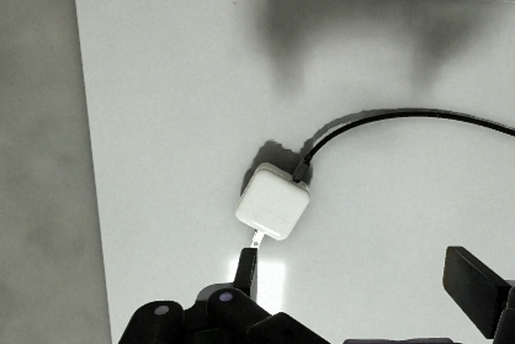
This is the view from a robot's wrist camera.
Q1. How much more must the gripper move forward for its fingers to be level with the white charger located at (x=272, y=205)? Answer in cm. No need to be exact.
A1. 8 centimetres more.

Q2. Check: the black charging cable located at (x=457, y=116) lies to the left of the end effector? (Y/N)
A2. N

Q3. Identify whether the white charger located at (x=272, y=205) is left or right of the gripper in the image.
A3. It's left for the white charger located at (x=272, y=205).

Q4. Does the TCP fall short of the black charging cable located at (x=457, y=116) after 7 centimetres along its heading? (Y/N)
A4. Y

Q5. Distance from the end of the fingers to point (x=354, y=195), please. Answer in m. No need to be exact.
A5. Looks like 0.11 metres.

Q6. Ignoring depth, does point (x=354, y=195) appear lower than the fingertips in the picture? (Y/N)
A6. N.

